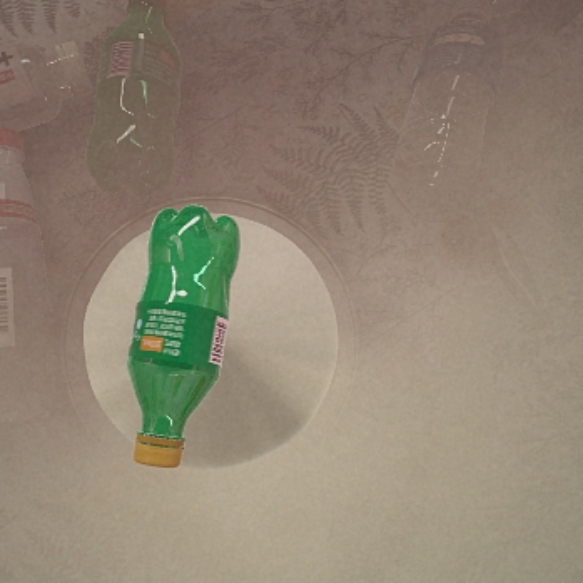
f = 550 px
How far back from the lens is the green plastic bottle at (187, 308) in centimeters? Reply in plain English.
Relative to the camera, the green plastic bottle at (187, 308) sits at a depth of 32.7 centimeters.
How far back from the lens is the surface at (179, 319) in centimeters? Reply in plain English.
Relative to the camera, the surface at (179, 319) sits at a depth of 32.6 centimeters.
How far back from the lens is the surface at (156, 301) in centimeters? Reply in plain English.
Relative to the camera, the surface at (156, 301) sits at a depth of 33.0 centimeters.
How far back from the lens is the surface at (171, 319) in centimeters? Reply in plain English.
Relative to the camera, the surface at (171, 319) sits at a depth of 32.5 centimeters.
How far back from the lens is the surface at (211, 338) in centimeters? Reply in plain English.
Relative to the camera, the surface at (211, 338) sits at a depth of 33.5 centimeters.
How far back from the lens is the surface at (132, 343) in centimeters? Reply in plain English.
Relative to the camera, the surface at (132, 343) sits at a depth of 33.5 centimeters.
